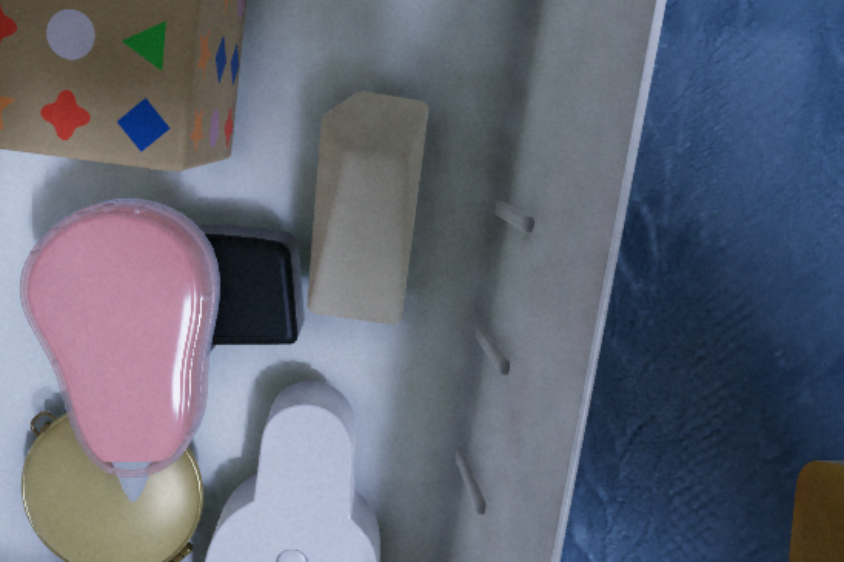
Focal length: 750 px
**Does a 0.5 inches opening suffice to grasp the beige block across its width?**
no

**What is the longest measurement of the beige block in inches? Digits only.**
2.4

